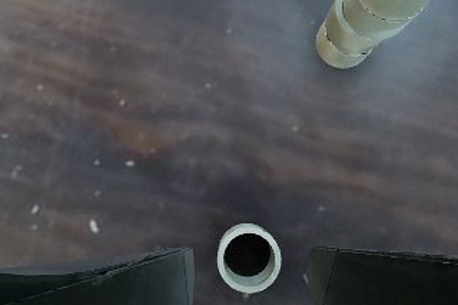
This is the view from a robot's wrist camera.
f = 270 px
What's the distance from the claw tips to the pipe ring at x=245, y=281?
A: 12mm
B: 23mm
C: 43mm
D: 79mm
B
What is the Euclidean distance from the gripper fingertips to point x=452, y=10?
A: 197mm
B: 312mm
C: 78mm
D: 124mm
D
